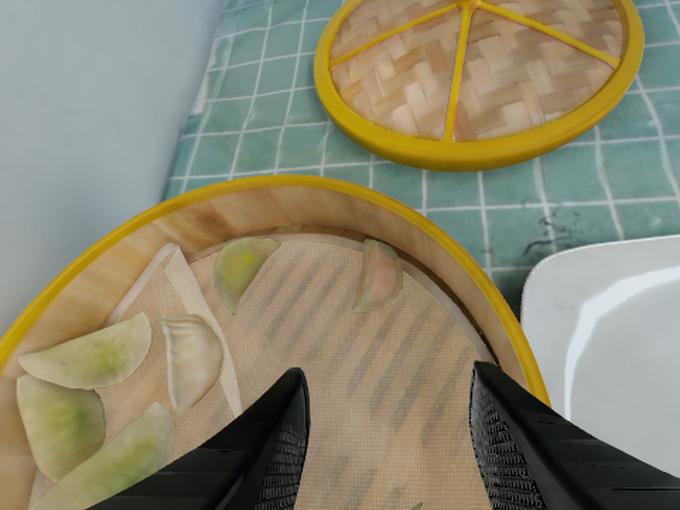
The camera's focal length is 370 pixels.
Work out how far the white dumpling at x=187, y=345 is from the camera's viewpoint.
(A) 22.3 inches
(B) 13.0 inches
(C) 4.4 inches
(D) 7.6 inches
(D)
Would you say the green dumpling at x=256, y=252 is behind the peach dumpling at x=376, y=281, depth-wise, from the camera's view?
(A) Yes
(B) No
(A)
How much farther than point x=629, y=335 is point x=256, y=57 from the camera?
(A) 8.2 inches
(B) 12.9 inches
(A)
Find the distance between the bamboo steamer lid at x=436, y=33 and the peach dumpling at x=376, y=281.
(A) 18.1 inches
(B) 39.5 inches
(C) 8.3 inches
(C)
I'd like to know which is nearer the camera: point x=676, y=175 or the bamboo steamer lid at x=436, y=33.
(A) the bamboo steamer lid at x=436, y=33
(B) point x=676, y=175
(B)
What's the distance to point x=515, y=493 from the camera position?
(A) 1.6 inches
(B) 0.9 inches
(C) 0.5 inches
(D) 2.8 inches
(D)
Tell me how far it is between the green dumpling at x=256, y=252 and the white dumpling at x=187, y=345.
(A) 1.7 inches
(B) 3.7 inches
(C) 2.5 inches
(C)
